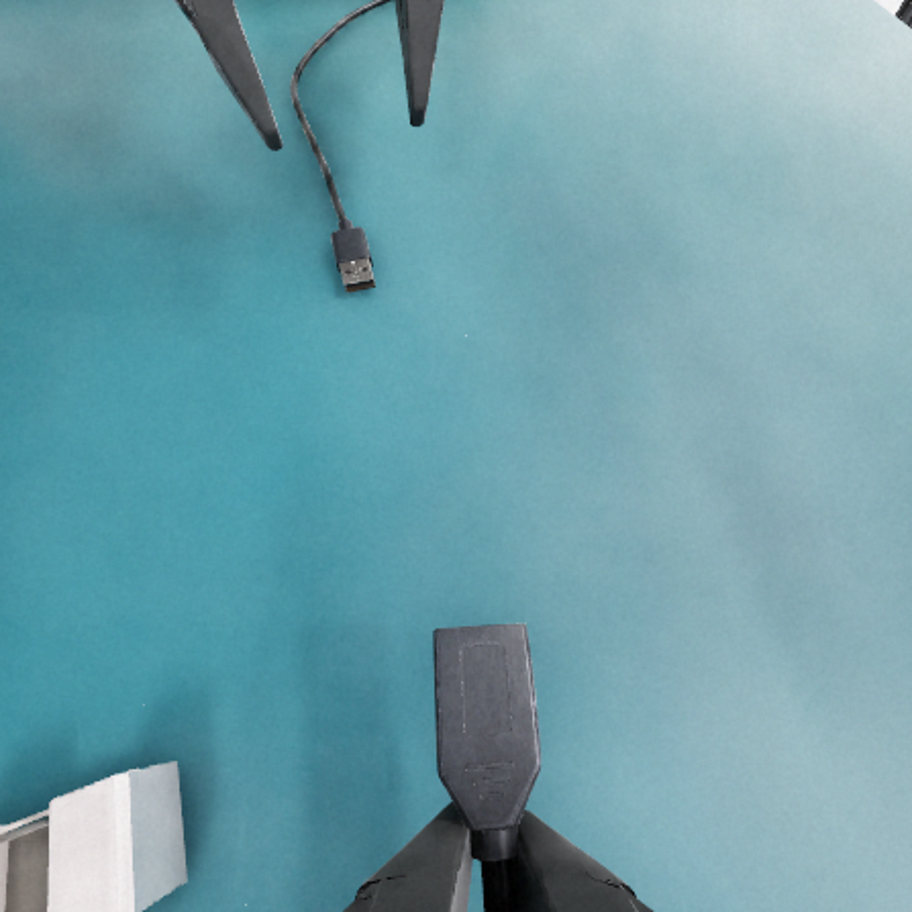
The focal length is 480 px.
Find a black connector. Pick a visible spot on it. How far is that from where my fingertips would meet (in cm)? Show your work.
Where the fingertips would meet: pixel (490, 831), depth: about 8.3 cm
Black connector: pixel (472, 772), depth: about 7.7 cm
Ahead = object depth - fingertip depth = 7.7 - 8.3 = -0.6 cm
Right of the fingertips: about -0.3 cm
Down from the fingertips: about -1.4 cm
Distance = sqrt(ahead^2 + right^2 + down^2) = sqrt((-0.6)^2 + (-0.3)^2 + (-1.4)^2) = 1.6 cm
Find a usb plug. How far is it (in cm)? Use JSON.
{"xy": [356, 241], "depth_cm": 19.2}
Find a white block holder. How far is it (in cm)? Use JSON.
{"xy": [74, 851], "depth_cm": 9.3}
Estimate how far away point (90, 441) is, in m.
0.159
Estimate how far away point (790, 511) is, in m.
0.148
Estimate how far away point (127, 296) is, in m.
0.189
